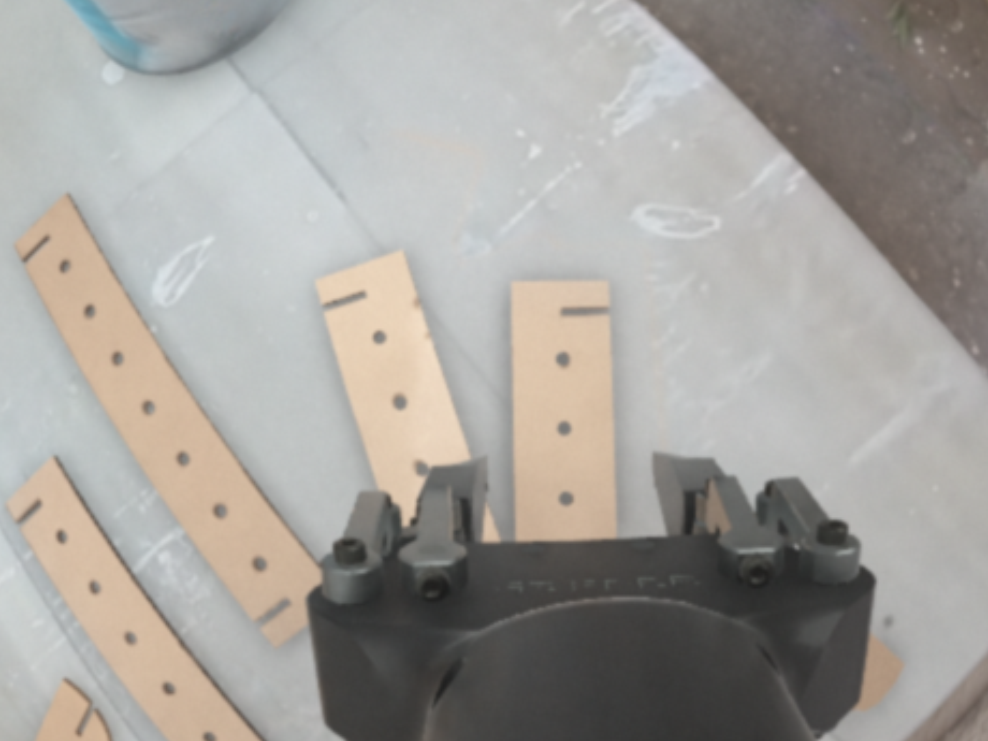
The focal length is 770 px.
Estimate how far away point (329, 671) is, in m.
0.105
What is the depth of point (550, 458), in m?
0.257
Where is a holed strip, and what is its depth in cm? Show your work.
Location: (557, 400)
Edge pixels: (513, 411), (612, 410)
Apparent size = sqrt((612 - 513)^2 + (411 - 410)^2) = 99 px
Actual size ≈ 3.4 cm
Depth = focal length * actual size / apparent size = 770 * 3.4 / 99 = 26.4 cm
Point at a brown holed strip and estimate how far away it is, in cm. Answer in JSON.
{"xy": [138, 611], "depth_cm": 24.0}
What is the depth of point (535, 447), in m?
0.257
